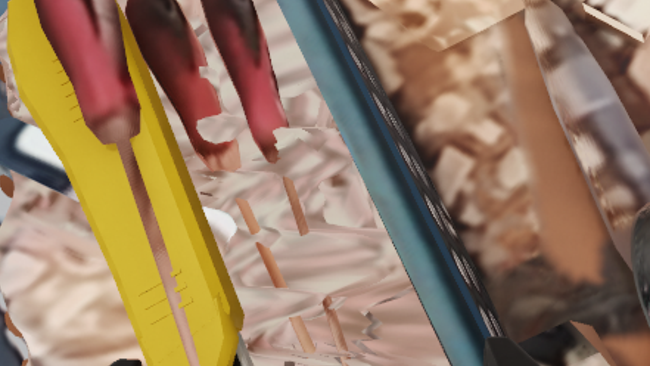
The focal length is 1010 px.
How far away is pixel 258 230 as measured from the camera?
266 mm

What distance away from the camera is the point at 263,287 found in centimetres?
26.9

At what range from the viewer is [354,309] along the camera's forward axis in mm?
262

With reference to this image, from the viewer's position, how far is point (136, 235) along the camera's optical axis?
25.5 cm

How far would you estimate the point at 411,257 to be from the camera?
18.4 cm

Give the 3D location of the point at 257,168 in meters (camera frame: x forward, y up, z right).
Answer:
(0.274, 0.004, -0.018)

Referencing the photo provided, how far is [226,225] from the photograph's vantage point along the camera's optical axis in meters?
0.267

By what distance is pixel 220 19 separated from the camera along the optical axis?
26.8 centimetres

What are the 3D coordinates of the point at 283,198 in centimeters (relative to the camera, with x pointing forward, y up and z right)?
(27.0, -0.4, -1.1)

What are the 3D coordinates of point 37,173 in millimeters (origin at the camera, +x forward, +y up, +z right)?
(287, 3, -81)

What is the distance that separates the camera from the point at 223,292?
0.810 feet

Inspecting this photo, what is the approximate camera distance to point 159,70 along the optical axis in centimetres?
27.0
